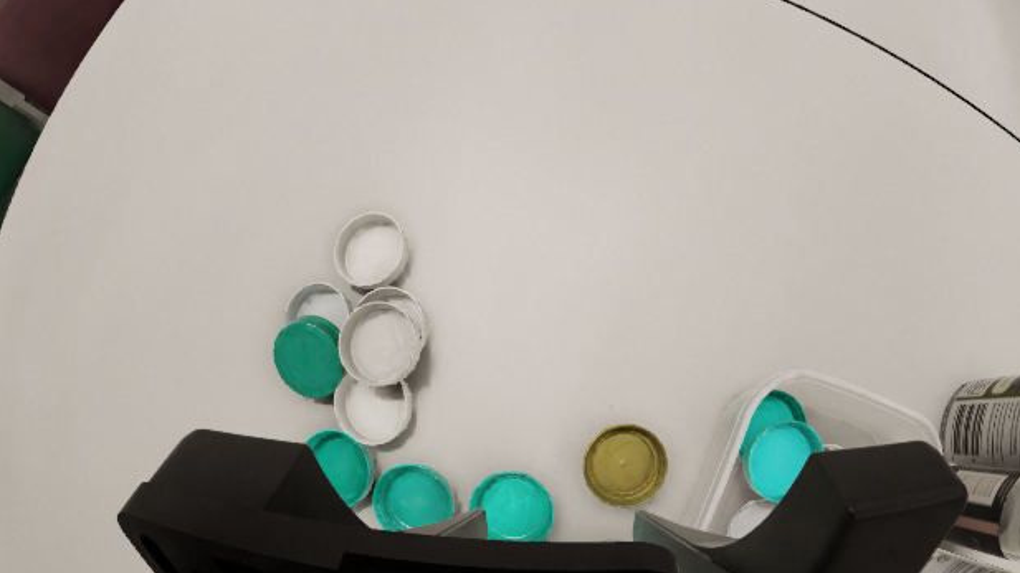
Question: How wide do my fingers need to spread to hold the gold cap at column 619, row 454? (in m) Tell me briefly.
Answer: The width of the gold cap at column 619, row 454 is 0.041 meters.

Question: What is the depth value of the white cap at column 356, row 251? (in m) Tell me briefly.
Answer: The camera is separated from the white cap at column 356, row 251 by 0.247 meters.

